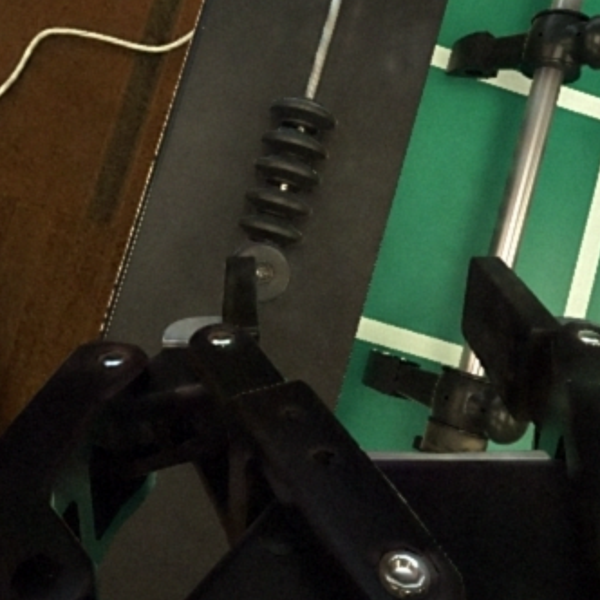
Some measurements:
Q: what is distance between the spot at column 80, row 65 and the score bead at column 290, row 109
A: 95.5 cm
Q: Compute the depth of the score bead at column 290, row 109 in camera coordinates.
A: 29.2 cm
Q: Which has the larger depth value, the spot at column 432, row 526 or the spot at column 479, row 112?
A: The spot at column 479, row 112
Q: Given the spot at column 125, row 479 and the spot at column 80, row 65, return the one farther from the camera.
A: The spot at column 80, row 65
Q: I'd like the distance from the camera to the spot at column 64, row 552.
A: 7.9 cm
